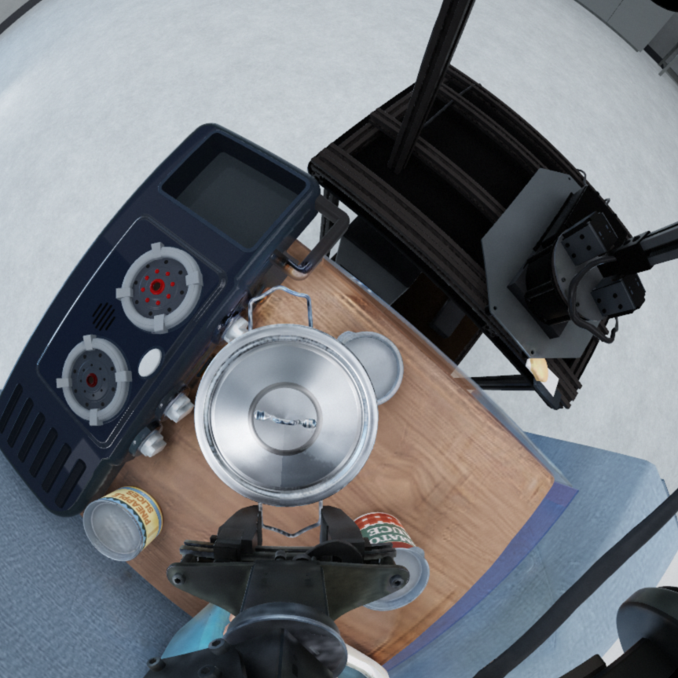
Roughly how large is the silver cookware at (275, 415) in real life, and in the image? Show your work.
True size ≈ 10.1 cm
Edges: (194, 415), (378, 415)
Apparent size = 378 - 194 = 184 px
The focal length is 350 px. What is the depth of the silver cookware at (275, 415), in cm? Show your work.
Distance from the camera = focal length * true size / apparent size = 350 * 10.1 / 184 = 19.2 cm
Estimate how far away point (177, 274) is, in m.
0.300
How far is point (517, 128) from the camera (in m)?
0.417
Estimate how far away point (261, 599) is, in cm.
9.3
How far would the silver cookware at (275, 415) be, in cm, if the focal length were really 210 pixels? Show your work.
Distance from the camera = focal length * true size / apparent size = 210 * 10.1 / 184 = 11.5 cm
